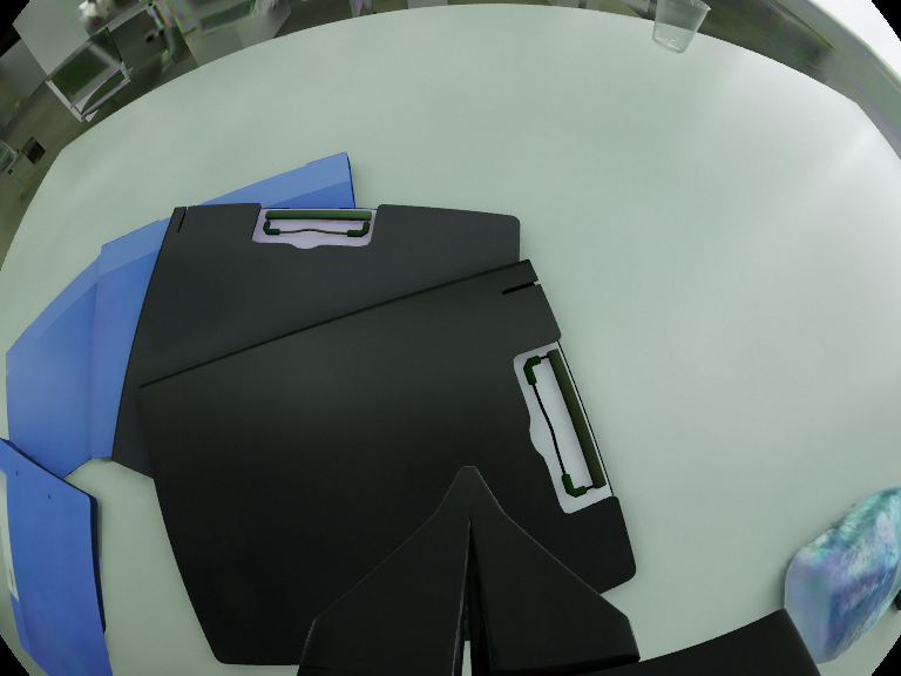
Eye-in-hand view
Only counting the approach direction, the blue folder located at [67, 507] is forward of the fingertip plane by 2.5 centimeters.
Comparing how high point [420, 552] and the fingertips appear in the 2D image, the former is lower.
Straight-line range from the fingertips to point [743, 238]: 36.6 centimeters.
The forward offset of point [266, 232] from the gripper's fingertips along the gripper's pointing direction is 19.2 centimeters.
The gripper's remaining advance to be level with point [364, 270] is 17.1 centimeters.
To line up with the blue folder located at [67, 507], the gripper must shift left.
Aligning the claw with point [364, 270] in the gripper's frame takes 7.3 centimeters to the left and 3.6 centimeters up.
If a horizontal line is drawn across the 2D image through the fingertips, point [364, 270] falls above it.
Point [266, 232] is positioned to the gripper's left.
